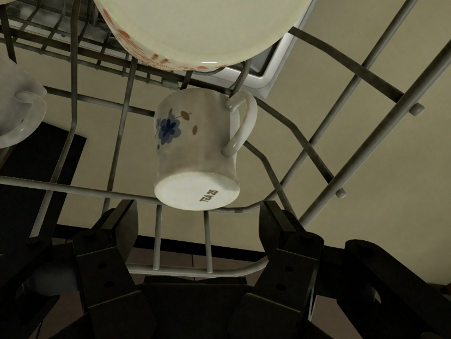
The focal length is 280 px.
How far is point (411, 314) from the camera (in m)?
0.071
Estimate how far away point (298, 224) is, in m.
0.127
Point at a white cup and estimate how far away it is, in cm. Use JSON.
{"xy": [208, 134], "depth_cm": 17.1}
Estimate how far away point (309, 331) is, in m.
0.065
